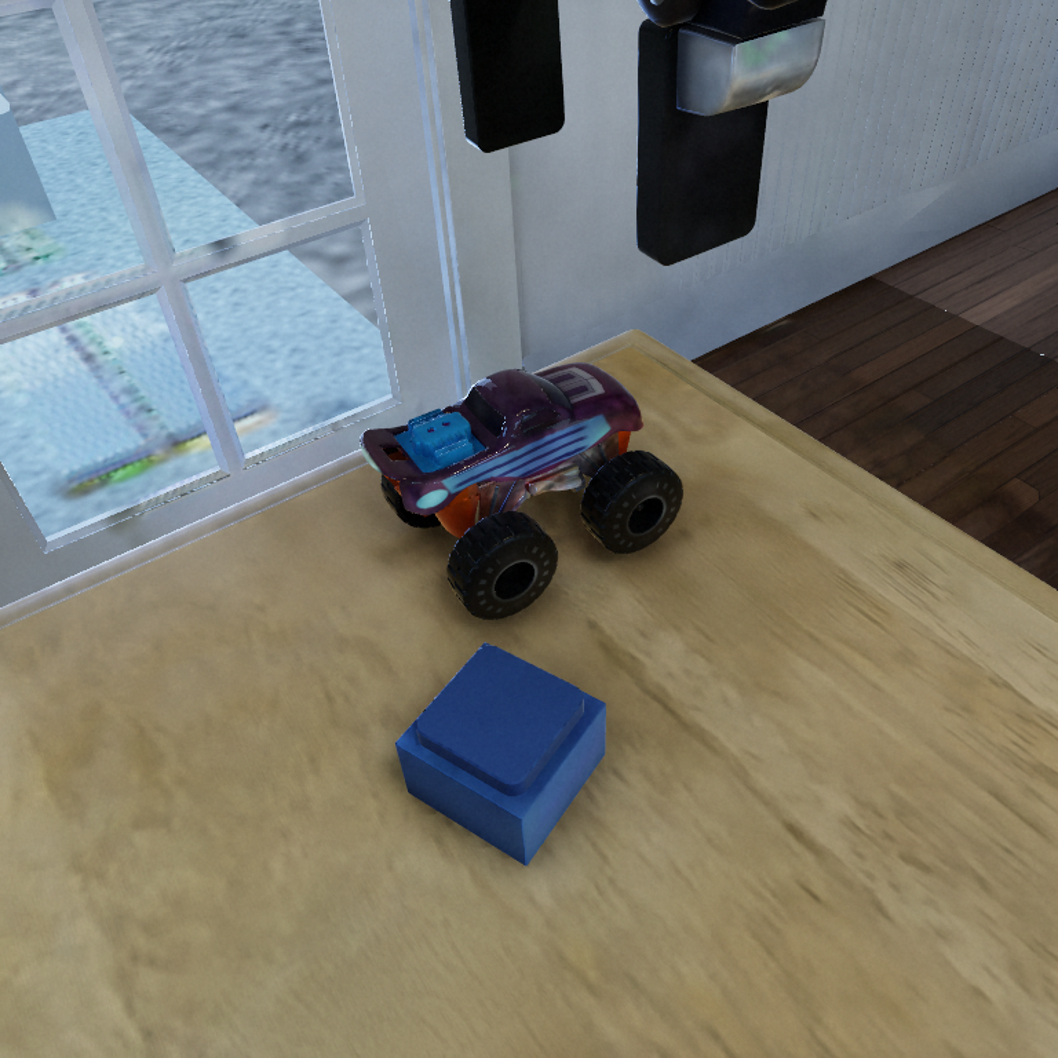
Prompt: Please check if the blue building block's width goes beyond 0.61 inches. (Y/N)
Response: Y

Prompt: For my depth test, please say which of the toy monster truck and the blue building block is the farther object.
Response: The toy monster truck is more distant.

